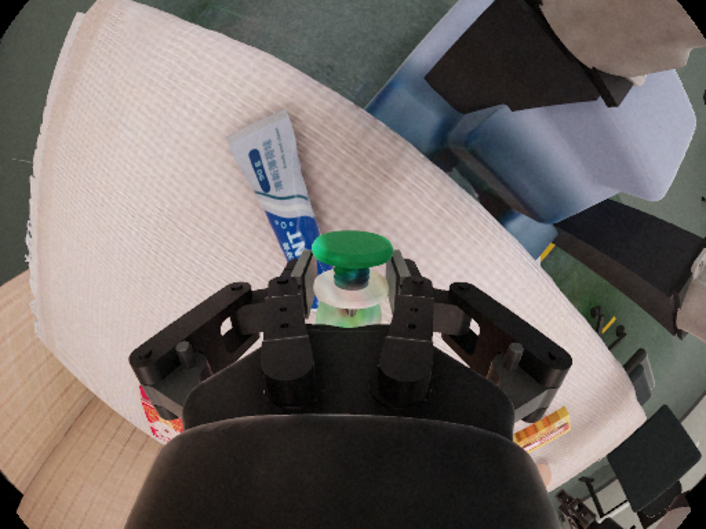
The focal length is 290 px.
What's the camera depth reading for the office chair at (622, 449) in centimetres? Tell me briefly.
Around 80.4 cm.
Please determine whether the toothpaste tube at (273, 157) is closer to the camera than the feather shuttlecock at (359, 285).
no
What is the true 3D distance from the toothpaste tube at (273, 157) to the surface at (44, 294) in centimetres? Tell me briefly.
Straight line: 54.2 cm.
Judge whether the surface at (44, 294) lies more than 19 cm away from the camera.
yes
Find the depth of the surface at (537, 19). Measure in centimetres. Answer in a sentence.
It's roughly 15.9 cm from the lens.
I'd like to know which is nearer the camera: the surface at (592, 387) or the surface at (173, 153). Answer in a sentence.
The surface at (173, 153) is in front.
